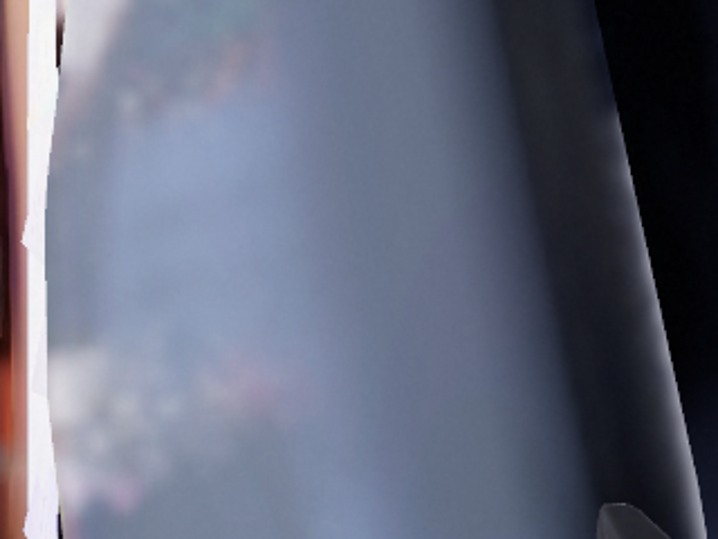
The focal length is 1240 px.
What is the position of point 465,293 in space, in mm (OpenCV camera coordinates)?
(11, 2, 128)

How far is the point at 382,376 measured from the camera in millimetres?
142

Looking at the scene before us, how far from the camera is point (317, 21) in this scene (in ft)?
0.481

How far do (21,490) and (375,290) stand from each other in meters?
0.453

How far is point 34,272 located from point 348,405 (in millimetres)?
401

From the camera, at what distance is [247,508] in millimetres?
197

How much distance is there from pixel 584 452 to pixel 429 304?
0.023 m

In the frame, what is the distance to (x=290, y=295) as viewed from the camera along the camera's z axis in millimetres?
165

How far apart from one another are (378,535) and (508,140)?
0.052 metres

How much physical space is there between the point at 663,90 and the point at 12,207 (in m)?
0.452

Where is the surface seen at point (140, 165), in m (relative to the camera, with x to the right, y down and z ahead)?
(-0.043, -0.021, 0.244)

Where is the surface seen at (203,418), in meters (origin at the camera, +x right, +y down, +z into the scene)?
(-0.027, 0.025, 0.218)

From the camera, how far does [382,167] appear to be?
0.138 m

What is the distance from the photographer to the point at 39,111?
0.520 meters

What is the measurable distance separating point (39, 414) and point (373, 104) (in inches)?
16.20

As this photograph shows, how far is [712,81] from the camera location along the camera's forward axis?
17.1cm

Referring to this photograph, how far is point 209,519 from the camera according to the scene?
0.221m

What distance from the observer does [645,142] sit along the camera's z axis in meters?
0.181
